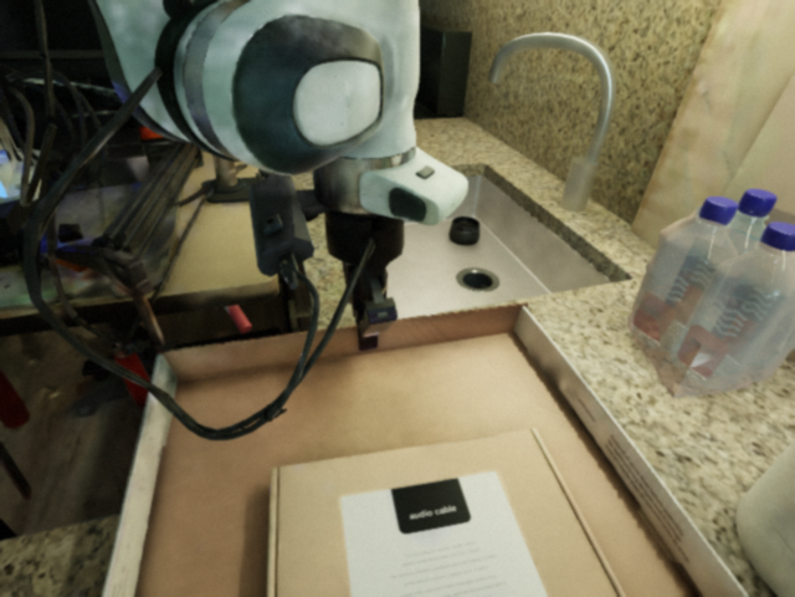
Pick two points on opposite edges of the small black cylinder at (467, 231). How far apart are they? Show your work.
Actual size: about 6.8 cm
Edges: (448, 231), (479, 231)
Size in pixels = 479 - 448 = 31 px
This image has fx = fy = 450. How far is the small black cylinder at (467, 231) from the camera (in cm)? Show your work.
Distance = focal length * actual size / size in pixels = 450 * 6.8 / 31 = 98.7 cm
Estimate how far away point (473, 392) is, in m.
0.472
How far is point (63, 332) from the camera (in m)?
0.288
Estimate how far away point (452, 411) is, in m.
0.451
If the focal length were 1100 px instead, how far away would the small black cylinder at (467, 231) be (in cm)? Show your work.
Distance = focal length * actual size / size in pixels = 1100 * 6.8 / 31 = 241.3 cm
